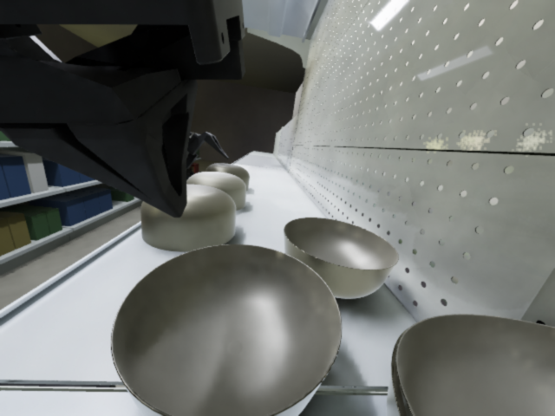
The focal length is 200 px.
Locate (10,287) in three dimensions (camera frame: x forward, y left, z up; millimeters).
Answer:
(1193, 1599, -476)

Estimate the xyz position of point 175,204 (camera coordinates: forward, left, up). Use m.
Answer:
(0.118, 0.061, 0.002)

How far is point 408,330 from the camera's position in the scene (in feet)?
0.362

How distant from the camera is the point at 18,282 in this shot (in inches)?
48.45

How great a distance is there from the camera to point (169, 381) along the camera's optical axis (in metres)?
0.106

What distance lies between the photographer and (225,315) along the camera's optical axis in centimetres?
15.9

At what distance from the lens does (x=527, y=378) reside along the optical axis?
0.353ft

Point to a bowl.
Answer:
(253, 337)

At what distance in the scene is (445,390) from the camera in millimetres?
107

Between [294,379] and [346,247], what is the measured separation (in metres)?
0.188

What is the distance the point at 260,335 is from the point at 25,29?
20.9cm

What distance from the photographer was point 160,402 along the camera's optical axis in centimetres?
9.2

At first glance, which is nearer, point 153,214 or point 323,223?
point 153,214

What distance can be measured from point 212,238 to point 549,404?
27.9 cm

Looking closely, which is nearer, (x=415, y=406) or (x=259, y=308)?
(x=415, y=406)

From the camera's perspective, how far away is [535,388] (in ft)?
0.344

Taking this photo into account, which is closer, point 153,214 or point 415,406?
point 415,406

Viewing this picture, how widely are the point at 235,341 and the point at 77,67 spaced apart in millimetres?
163
